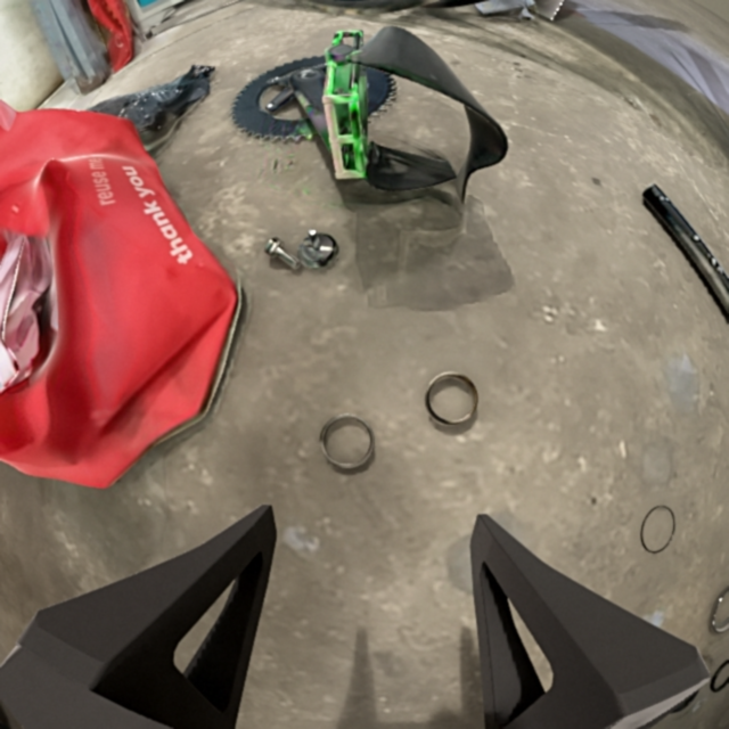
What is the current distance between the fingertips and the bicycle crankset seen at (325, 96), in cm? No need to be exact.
21 cm

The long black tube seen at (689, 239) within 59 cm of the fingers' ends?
yes

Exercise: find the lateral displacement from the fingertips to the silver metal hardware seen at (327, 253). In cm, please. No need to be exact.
left 4 cm

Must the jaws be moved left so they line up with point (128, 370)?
yes

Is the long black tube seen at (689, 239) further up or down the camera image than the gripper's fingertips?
up

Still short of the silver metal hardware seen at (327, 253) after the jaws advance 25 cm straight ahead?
no

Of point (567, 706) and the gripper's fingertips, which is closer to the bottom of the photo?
point (567, 706)

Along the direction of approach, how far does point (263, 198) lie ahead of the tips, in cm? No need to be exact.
25 cm

